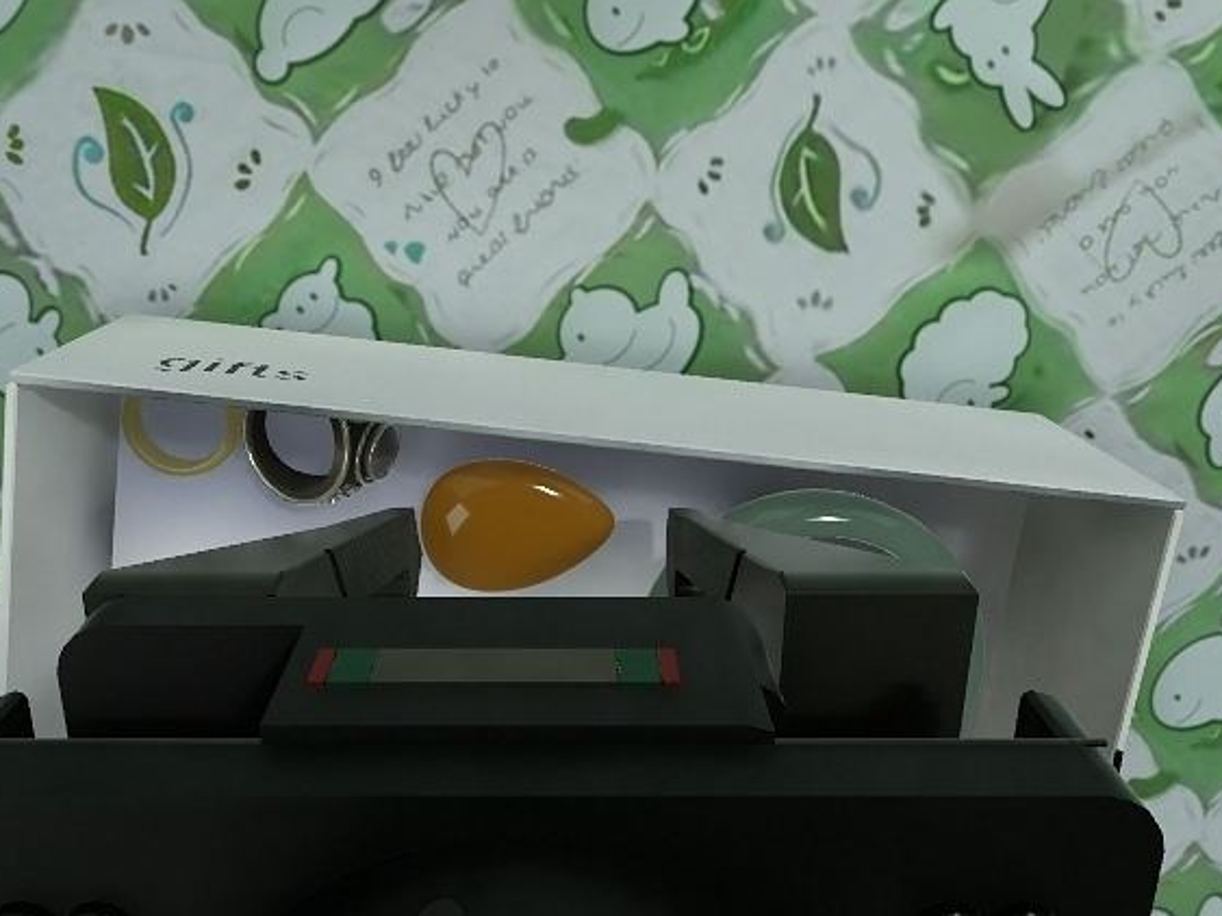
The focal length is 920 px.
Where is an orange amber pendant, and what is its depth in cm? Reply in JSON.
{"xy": [500, 548], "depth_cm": 18.0}
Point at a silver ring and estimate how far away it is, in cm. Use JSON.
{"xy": [361, 463], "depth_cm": 17.1}
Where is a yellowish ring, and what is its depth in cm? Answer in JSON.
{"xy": [137, 441], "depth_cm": 17.8}
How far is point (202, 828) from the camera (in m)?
0.073
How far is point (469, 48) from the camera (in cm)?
18.0
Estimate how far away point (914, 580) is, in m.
0.099
